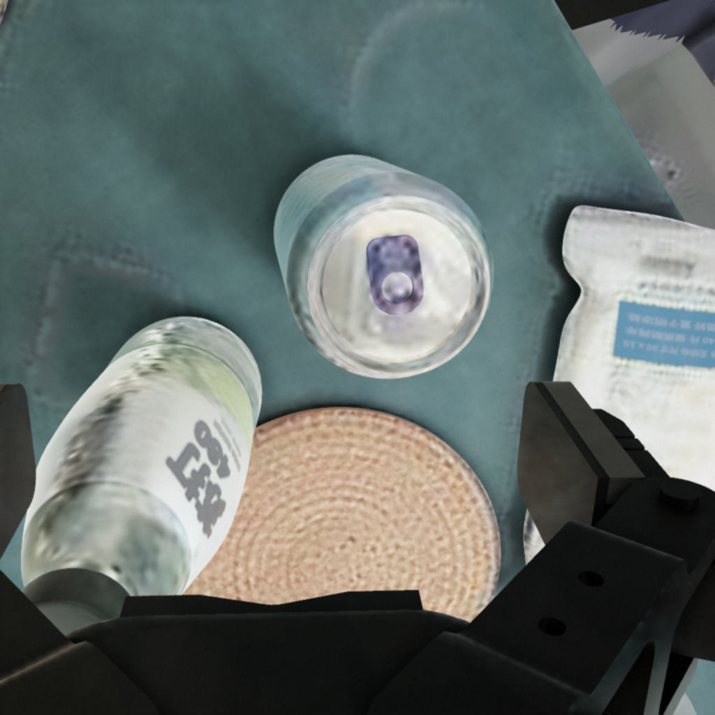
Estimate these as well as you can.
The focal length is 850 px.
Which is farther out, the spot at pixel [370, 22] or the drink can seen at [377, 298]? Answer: spot at pixel [370, 22]
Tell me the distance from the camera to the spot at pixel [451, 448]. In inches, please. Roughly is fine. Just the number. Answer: 16
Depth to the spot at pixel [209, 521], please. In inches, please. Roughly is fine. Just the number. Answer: 10
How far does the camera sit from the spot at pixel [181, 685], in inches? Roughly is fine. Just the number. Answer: 3
